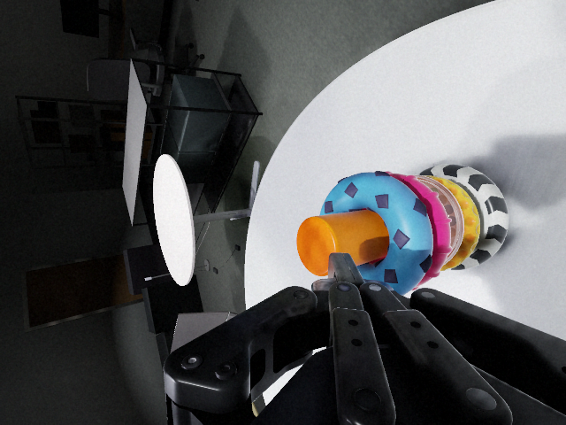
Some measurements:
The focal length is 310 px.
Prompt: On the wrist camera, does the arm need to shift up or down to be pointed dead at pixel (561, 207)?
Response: up

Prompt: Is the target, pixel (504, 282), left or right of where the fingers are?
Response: right

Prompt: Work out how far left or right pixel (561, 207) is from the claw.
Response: 193 mm to the right

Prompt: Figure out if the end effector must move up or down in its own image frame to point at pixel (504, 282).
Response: down

